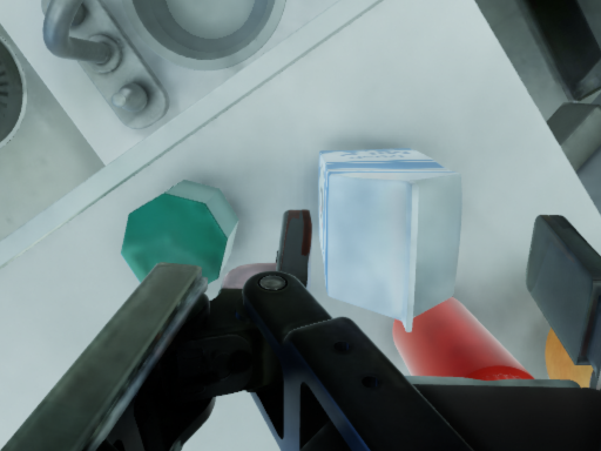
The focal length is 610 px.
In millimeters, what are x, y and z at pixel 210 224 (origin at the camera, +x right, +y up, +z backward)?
(-33, 0, -221)

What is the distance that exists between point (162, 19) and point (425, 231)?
551 millimetres

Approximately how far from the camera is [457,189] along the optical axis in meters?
0.178

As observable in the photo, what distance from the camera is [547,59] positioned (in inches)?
40.95

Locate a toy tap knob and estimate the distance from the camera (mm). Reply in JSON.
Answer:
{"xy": [129, 99], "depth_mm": 571}

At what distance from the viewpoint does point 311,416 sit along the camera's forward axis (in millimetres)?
102

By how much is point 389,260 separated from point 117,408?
9.7 centimetres

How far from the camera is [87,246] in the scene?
0.264 metres

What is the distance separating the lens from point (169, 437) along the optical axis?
0.114 m

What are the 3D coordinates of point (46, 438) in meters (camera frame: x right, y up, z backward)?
(-0.032, -0.027, -0.077)

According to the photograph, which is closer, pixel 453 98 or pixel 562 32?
pixel 453 98

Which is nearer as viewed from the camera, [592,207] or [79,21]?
[592,207]

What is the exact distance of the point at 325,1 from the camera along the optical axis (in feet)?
1.974

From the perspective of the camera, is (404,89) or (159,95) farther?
(159,95)

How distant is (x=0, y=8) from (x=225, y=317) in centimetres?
60.7

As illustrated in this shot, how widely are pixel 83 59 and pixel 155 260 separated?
37.4cm

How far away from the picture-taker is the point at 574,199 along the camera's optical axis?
25.8 cm

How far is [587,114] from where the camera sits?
0.584 metres
